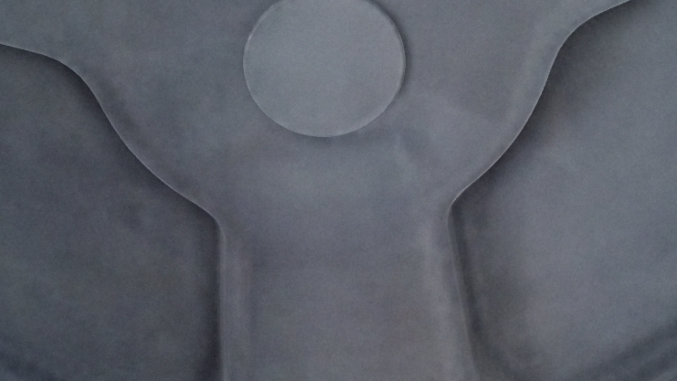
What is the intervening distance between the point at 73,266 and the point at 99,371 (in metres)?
0.031

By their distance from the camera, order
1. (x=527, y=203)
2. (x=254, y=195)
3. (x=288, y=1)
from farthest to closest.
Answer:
(x=527, y=203) > (x=254, y=195) > (x=288, y=1)

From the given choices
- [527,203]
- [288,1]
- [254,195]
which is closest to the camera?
[288,1]

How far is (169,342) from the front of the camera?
183 millimetres

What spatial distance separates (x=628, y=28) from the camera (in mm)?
144

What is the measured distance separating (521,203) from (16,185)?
9.9 centimetres

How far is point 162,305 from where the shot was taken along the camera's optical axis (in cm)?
17.7

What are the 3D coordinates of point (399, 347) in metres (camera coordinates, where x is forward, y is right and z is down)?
(0.164, 0.012, 0.031)

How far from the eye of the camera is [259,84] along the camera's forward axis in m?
0.129

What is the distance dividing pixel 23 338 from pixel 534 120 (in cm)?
11.9

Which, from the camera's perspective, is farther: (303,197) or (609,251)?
(609,251)

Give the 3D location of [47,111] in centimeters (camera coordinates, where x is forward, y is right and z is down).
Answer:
(15.0, -5.3, -1.5)

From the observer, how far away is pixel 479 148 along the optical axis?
5.46 inches

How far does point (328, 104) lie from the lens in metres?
0.132

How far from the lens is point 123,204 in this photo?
162 millimetres

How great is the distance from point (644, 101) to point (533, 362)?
6.8 cm

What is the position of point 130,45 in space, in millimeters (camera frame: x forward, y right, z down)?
(127, -32, -22)

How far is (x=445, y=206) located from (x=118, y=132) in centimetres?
5.8

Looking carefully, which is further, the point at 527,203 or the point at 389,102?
the point at 527,203

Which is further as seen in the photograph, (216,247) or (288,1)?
(216,247)

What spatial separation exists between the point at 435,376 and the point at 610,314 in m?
0.044

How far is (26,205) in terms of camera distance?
0.162 metres

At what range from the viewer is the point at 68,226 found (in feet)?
0.541
